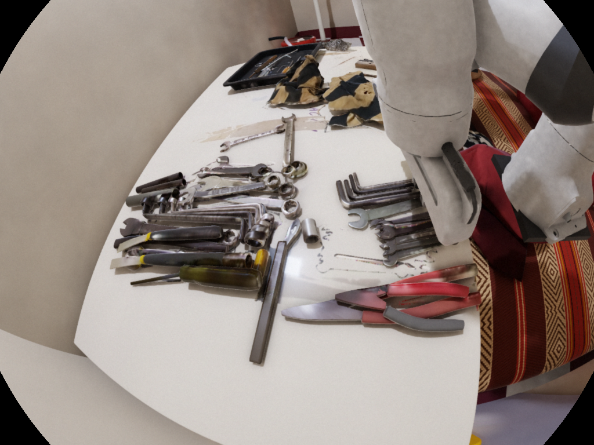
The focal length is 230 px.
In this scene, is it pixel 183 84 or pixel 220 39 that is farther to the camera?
pixel 220 39

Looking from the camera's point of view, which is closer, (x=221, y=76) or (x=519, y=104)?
(x=221, y=76)

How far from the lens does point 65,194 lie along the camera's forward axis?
30.1 cm

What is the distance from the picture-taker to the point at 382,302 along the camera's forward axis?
21.5 cm

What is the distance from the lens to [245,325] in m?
0.253

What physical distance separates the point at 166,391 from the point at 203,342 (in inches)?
4.03

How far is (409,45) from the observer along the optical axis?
0.313 feet

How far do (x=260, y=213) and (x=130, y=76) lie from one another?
0.562m

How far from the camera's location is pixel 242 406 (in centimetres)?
19.8

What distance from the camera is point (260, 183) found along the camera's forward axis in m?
0.354

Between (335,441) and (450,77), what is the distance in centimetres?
33.6

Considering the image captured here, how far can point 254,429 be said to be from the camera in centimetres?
18.0

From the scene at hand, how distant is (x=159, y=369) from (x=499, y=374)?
0.766 metres

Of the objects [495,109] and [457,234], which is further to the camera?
[495,109]

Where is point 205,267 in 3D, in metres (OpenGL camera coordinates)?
(-0.119, -0.059, -0.278)

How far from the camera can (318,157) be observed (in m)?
0.378

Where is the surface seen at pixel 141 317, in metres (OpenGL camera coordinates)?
(-0.246, -0.151, -0.284)
